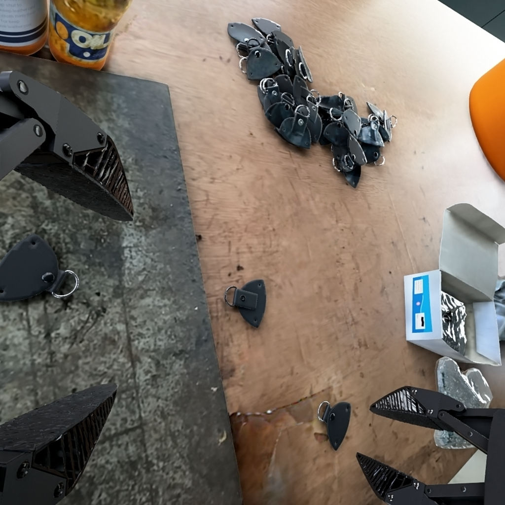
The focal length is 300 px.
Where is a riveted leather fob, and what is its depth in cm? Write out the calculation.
Location: (21, 262)
Edge pixels: (35, 234), (39, 293)
Span in the image = sqrt((39 - 35)**2 + (293 - 234)**2) = 59 px
Real span ~ 4.5 cm
Depth = focal length * real span / span in the image = 300 * 4.5 / 59 = 22.9 cm
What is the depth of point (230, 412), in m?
0.29
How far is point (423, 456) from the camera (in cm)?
40.8
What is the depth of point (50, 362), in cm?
21.8
